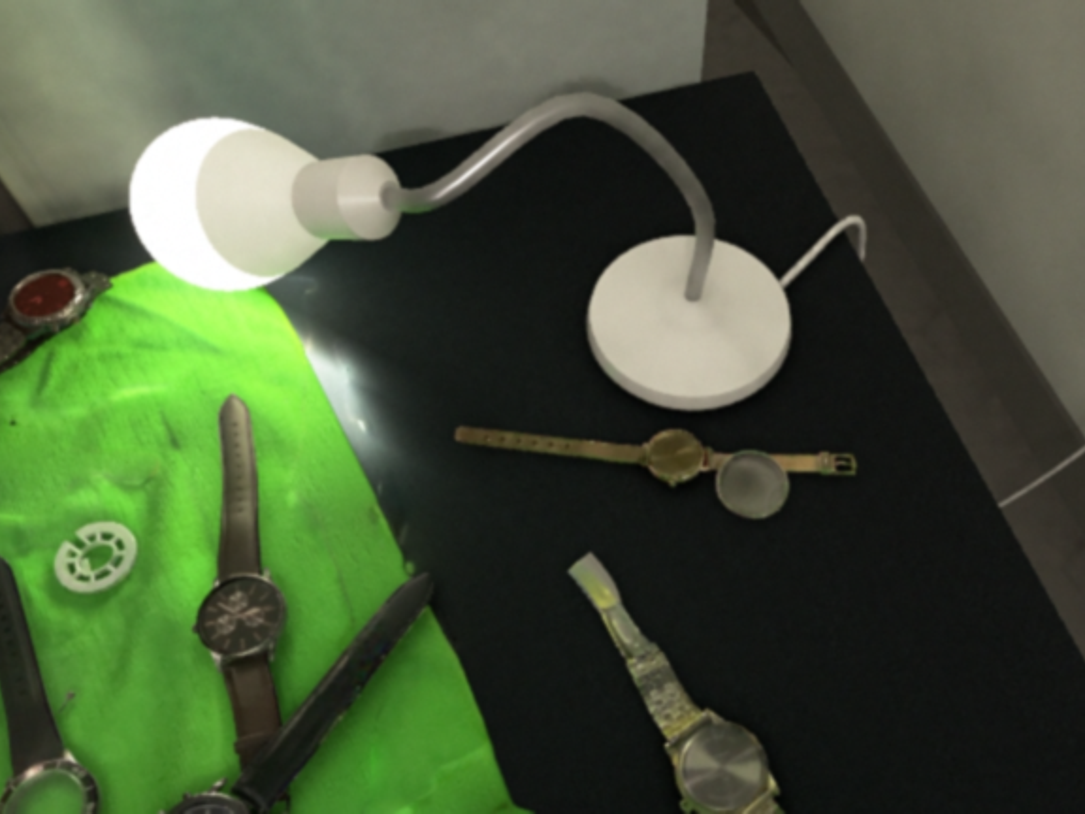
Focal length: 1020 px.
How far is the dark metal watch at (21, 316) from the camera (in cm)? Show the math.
Physical size ≈ 3.1 cm
Edge pixels: (8, 297), (41, 346)
Size in the image = √((41 - 8)² + (346 - 297)²) = 59 px
Distance from the camera = focal length · physical size / size in the image = 1020 · 3.1 / 59 = 53.6 cm
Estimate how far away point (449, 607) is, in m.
0.504
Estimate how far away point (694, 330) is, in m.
0.572
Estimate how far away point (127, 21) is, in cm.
58.8
